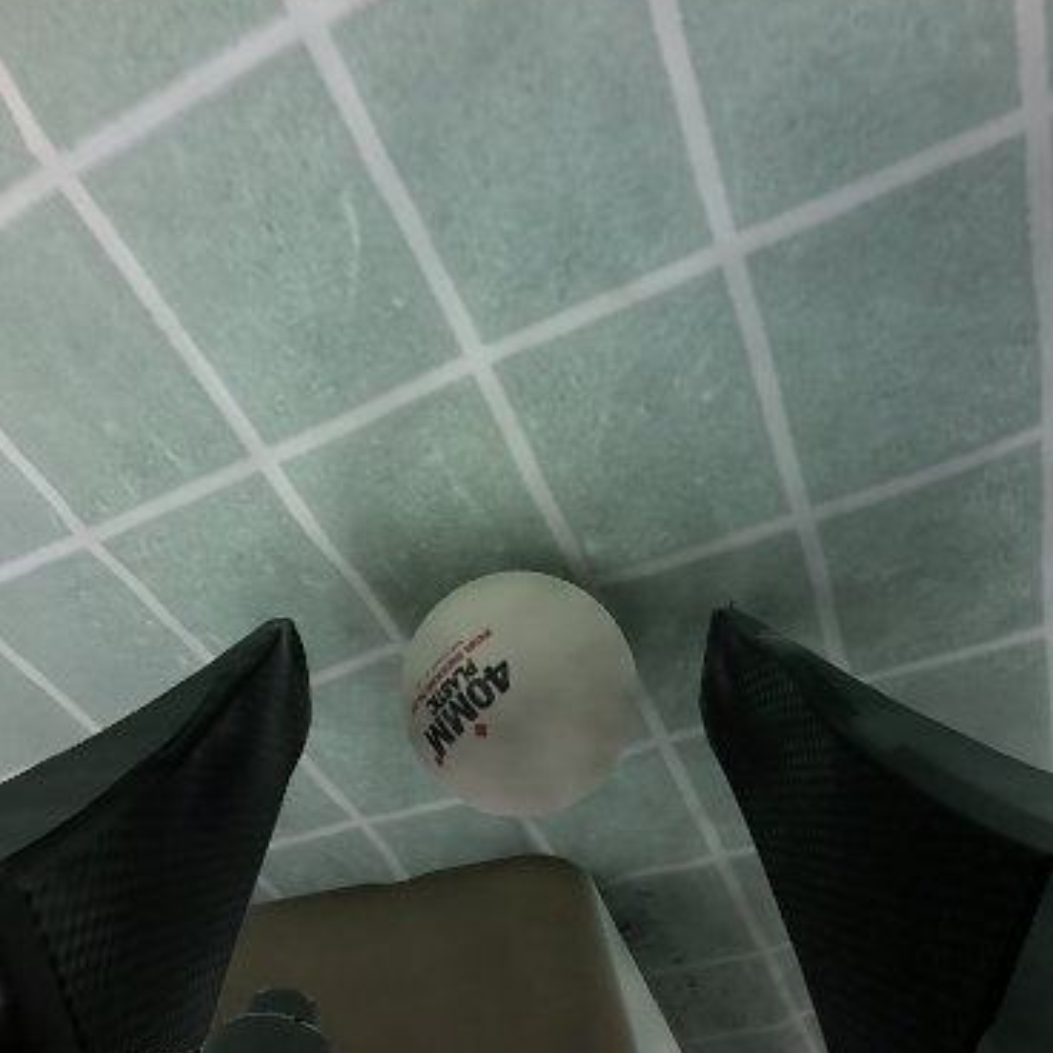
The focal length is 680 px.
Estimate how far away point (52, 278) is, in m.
0.099
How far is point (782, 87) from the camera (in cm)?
8.7
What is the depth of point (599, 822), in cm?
16.7
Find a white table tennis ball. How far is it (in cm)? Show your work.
Location: (505, 711)
Edge pixels: (519, 572), (519, 815)
Span in pixels = 815 - 572 = 243 px
True span ≈ 3.7 cm
Depth = focal length × true span / span in pixels = 680 × 3.7 / 243 = 10.4 cm
